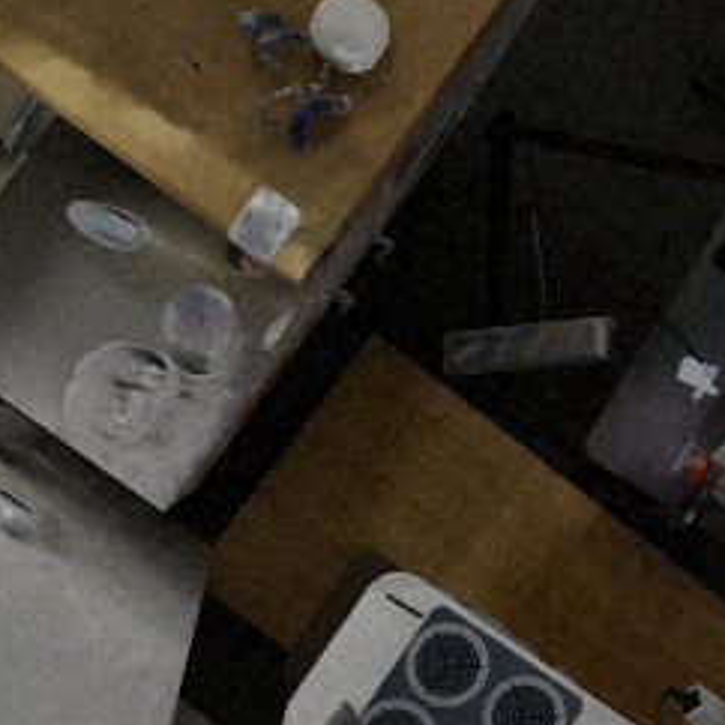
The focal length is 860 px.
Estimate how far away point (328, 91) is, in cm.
69.8
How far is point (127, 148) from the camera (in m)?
0.691
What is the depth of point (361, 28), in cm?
65.7
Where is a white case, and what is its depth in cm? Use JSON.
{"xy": [250, 229], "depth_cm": 67.4}
